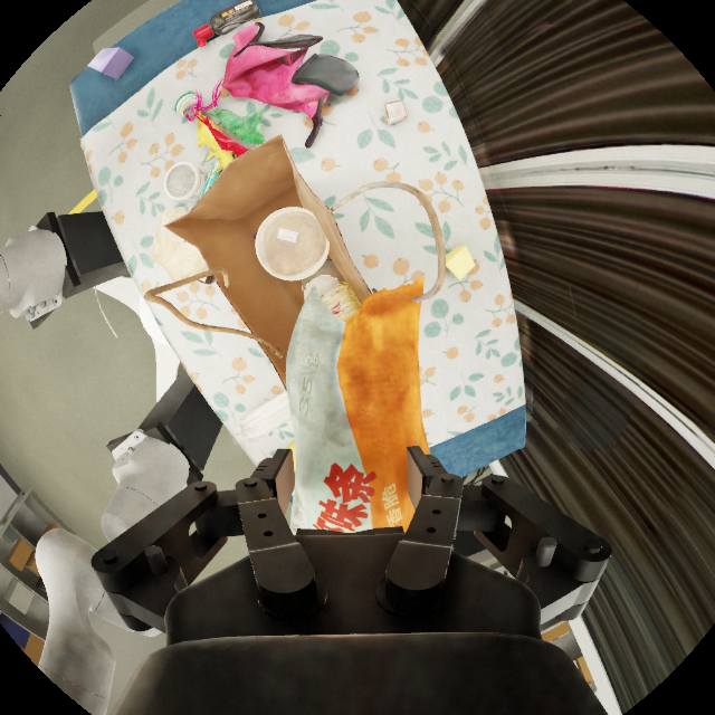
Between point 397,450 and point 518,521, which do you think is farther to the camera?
point 397,450

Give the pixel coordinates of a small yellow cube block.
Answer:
(457,266)

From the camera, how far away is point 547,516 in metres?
0.071

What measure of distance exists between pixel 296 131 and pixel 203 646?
1.649ft

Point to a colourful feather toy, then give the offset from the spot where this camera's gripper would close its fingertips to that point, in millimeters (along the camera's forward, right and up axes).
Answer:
(212, 140), offset (176, -199, 359)

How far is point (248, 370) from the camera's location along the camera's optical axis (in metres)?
0.515

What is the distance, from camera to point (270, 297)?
36.0 centimetres

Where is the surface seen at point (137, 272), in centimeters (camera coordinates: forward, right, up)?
(41.7, -37.5, 14.6)

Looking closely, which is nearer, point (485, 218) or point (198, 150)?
point (198, 150)

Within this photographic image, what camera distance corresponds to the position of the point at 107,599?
24.3 cm

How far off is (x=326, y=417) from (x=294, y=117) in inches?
17.31

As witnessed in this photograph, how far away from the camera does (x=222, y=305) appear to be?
463 millimetres

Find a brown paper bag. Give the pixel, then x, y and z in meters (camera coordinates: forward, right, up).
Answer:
[212, 232], at (0.273, -0.148, 0.128)

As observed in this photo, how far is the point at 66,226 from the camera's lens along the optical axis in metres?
0.365

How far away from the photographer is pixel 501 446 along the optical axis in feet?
2.146

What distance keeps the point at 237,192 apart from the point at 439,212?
0.308 metres

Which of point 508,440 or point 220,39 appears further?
point 508,440

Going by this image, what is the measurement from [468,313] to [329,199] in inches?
11.70

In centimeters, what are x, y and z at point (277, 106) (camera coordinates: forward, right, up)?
(33.1, -11.6, 36.5)

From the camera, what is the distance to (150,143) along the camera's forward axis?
1.074ft
